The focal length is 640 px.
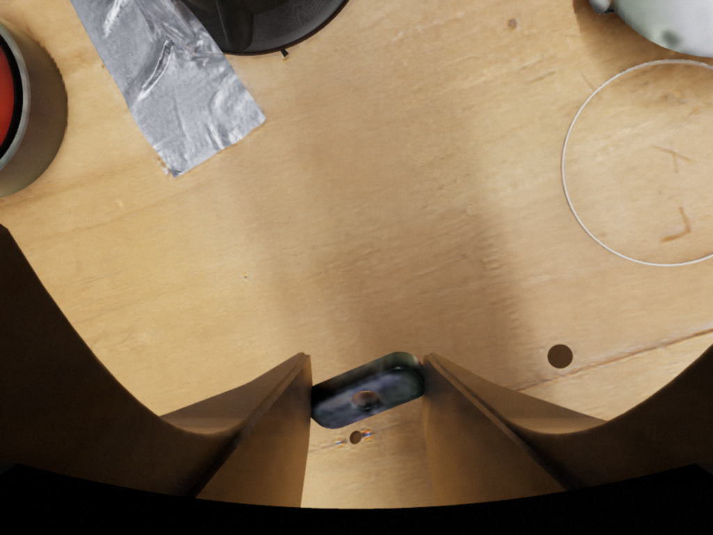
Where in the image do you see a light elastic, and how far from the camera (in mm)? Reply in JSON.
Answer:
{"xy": [675, 61], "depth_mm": 242}

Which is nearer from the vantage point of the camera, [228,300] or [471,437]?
[471,437]

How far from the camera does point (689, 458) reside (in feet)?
0.116

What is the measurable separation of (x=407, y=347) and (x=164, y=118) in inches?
5.59

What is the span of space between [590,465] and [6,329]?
42mm

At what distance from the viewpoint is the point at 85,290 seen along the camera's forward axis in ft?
0.921

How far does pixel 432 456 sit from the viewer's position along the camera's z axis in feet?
0.404

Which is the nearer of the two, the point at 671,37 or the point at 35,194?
the point at 671,37

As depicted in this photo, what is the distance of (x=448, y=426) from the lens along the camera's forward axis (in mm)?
104

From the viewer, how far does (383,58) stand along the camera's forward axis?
259mm

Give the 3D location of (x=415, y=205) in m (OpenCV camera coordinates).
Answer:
(0.024, -0.025, 0.260)

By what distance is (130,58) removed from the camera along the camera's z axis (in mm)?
273

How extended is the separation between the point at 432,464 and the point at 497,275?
0.475ft

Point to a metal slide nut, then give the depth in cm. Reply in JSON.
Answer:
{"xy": [335, 409], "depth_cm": 13.7}

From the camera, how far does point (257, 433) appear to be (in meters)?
0.075

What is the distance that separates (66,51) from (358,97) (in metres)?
0.131

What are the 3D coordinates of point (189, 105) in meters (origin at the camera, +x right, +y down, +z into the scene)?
(-0.071, -0.069, 0.270)

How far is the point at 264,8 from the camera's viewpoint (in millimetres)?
251
